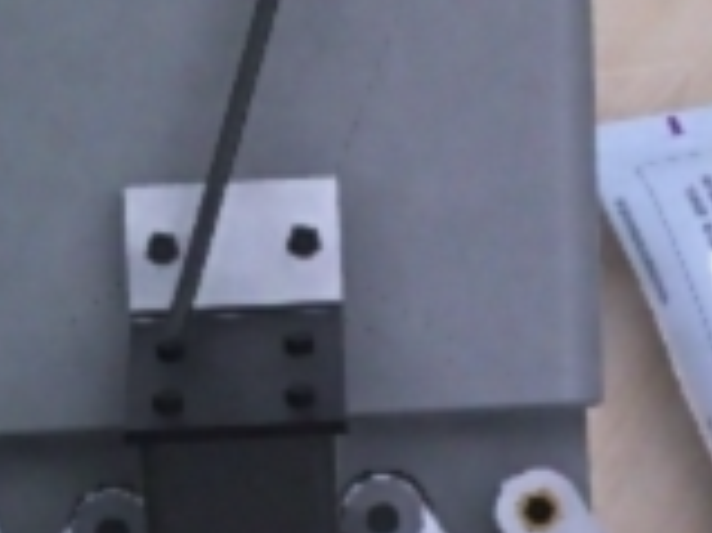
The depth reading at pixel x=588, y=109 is 58.3 cm.
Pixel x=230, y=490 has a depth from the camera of 54.8 cm.
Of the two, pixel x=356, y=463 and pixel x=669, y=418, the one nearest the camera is pixel x=356, y=463.
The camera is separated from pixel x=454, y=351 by 57.9 cm.
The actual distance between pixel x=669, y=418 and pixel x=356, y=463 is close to 32.0 cm.
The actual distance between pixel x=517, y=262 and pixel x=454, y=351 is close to 1.4 cm.
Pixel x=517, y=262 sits 57.9 cm from the camera.
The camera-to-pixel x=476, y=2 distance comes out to 57.9 cm.
